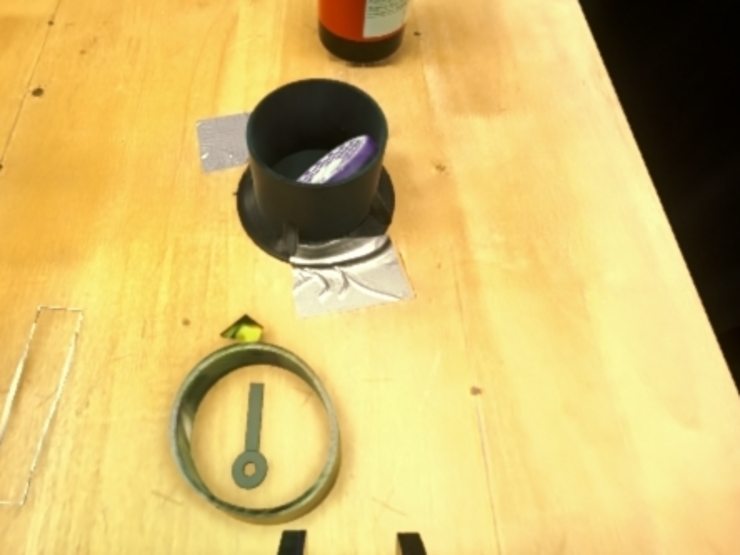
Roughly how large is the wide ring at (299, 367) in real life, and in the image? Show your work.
Real span ≈ 9.0 cm
Edge pixels: (187, 375), (329, 492)
Span in pixels = √((329 − 187)² + (492 − 375)²) = 184 px
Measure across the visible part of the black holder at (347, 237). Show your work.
Real span ≈ 13.8 cm
Edge pixels: (283, 85), (326, 313)
Span in pixels = √((326 − 283)² + (313 − 85)²) = 232 px
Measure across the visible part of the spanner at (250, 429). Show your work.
Real span ≈ 4.7 cm
Edge pixels: (250, 392), (250, 489)
Span in pixels = 489 − 392 = 97 px
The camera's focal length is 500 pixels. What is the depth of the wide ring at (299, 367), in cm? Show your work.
Distance from the camera = focal length × real span / span in pixels = 500 × 9.0 / 184 = 24.5 cm
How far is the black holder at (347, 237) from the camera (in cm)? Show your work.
Distance from the camera = focal length × real span / span in pixels = 500 × 13.8 / 232 = 29.7 cm
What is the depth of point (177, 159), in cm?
35.2
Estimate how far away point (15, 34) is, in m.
0.408
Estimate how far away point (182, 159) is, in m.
0.352
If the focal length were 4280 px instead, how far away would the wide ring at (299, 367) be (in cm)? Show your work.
Distance from the camera = focal length × real span / span in pixels = 4280 × 9.0 / 184 = 209.3 cm
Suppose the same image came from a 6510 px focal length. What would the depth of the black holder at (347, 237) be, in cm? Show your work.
Distance from the camera = focal length × real span / span in pixels = 6510 × 13.8 / 232 = 387.2 cm
